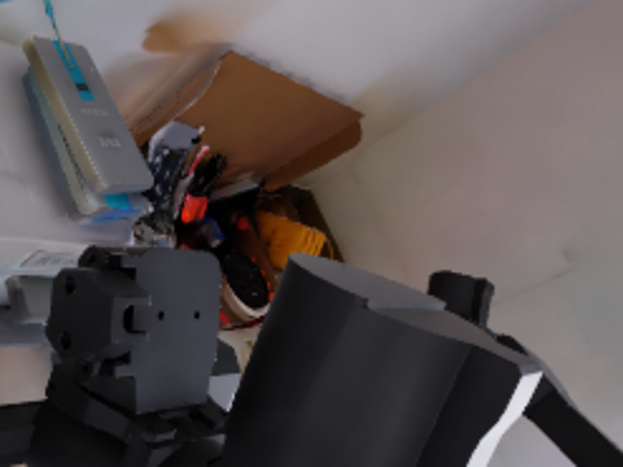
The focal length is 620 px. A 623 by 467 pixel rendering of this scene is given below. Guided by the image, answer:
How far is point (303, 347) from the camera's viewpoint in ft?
0.542

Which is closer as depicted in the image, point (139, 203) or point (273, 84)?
point (139, 203)

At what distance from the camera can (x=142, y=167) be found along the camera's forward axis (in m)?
0.493

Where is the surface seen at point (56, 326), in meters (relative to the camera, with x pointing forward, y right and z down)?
(0.191, -0.083, 0.031)

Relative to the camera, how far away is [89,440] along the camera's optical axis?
20.4cm

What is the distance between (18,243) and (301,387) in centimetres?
30.9

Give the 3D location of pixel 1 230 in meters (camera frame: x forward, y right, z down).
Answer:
(0.386, -0.208, -0.002)

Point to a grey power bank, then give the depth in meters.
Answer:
(107, 140), 0.471 meters

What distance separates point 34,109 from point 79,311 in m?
0.344

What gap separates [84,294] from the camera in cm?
18.5

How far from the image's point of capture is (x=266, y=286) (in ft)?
3.099

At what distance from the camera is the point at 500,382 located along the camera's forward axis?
0.532ft

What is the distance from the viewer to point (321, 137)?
96.4 centimetres

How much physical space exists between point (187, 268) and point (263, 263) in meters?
0.763

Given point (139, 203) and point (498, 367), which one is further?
point (139, 203)

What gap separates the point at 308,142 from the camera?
3.162 ft

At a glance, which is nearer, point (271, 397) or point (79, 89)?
point (271, 397)

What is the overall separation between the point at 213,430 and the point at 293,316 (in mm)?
78
